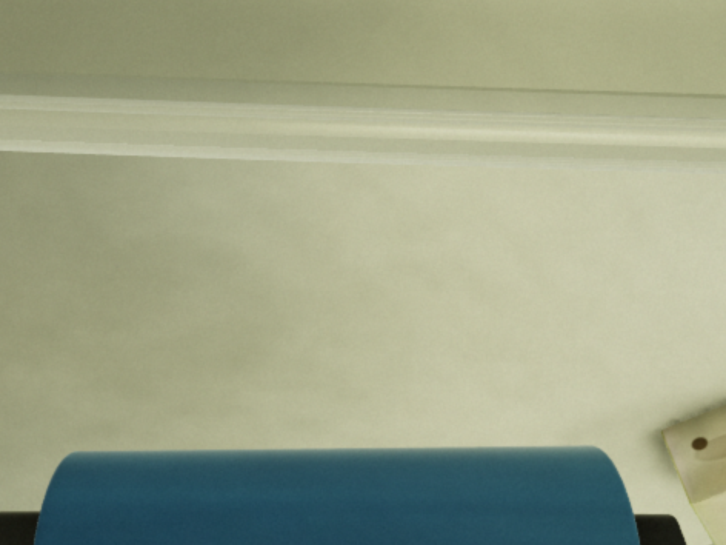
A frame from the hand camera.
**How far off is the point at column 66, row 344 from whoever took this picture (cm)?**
The camera is 26.0 cm from the point at column 66, row 344.

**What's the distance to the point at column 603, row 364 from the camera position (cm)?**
The point at column 603, row 364 sits about 27.3 cm away.

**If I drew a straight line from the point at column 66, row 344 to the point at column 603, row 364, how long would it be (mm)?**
~158 mm

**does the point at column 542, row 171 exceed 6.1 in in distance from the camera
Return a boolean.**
True

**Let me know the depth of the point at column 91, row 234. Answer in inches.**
The depth is 9.3 in.

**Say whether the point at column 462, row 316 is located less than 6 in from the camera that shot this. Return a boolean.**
False

